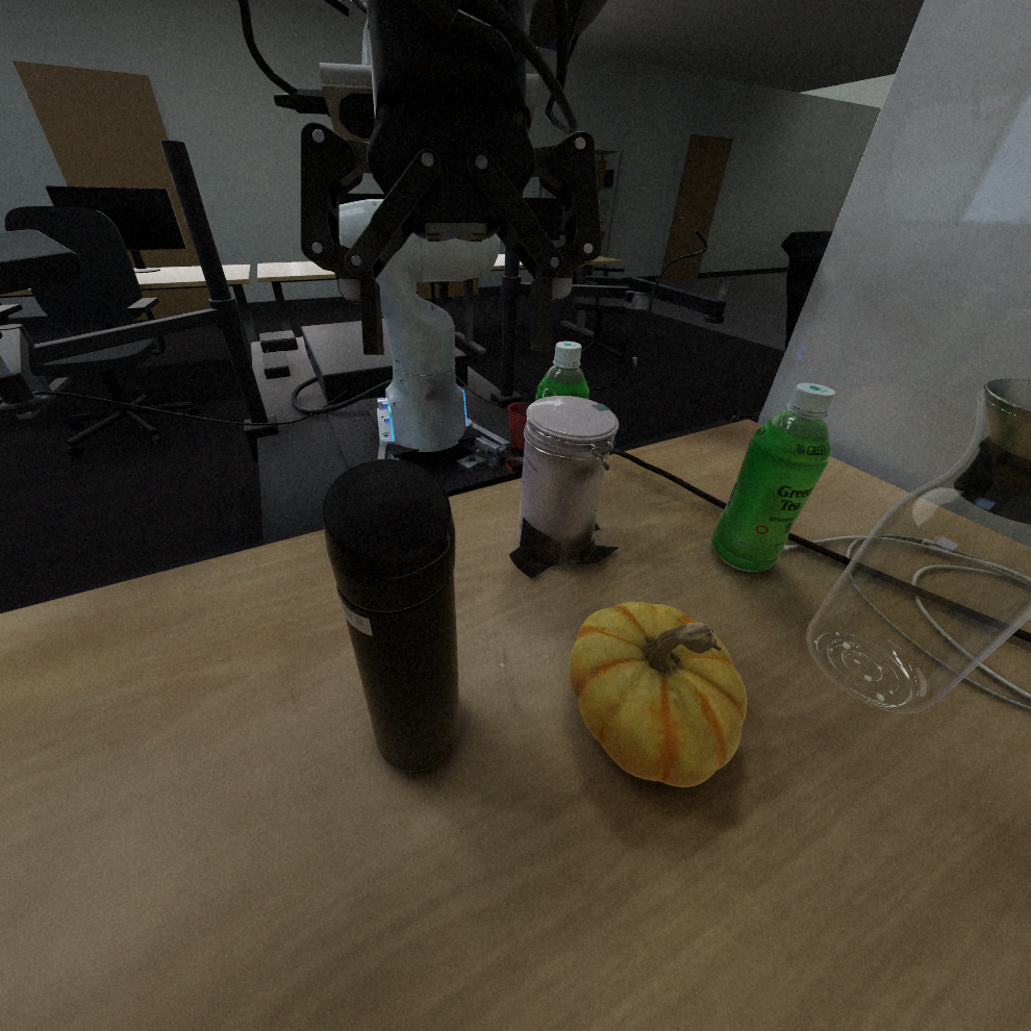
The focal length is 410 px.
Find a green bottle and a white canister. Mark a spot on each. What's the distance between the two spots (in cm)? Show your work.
Green bottle: at (758, 511), depth ≈ 41.8 cm
White canister: at (571, 480), depth ≈ 40.2 cm
Difference in the image plane ≈ 19.6 cm
Depth difference = 41.8 - 40.2 = 1.6 cm
Distance = √(difference in the image plane² + depth difference²) = √(19.6² + 1.6²) = 19.7 cm
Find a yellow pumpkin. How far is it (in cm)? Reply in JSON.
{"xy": [681, 732], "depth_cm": 26.1}
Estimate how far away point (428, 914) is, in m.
0.236
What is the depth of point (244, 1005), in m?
0.208
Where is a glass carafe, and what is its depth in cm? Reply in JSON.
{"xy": [965, 544], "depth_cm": 25.8}
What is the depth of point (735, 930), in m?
0.232
